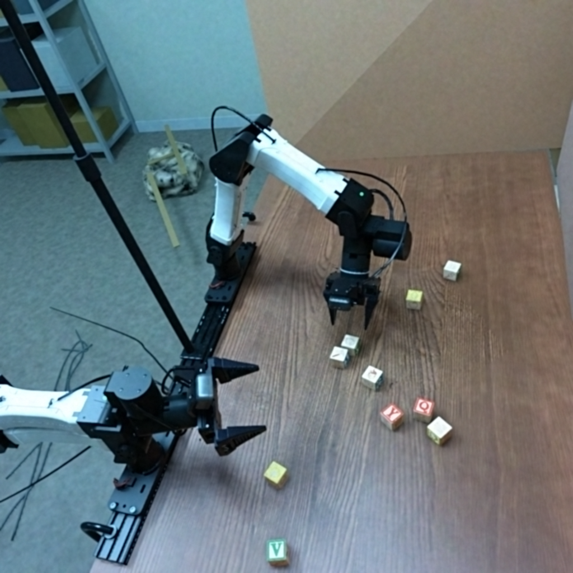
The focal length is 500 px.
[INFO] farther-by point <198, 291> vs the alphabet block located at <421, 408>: 1.47 meters.
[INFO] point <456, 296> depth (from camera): 1.11 meters.
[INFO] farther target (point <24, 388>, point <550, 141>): Point <24, 388>.
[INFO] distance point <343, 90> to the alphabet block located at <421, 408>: 0.94 meters.
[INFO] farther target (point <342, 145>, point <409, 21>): Point <342, 145>.
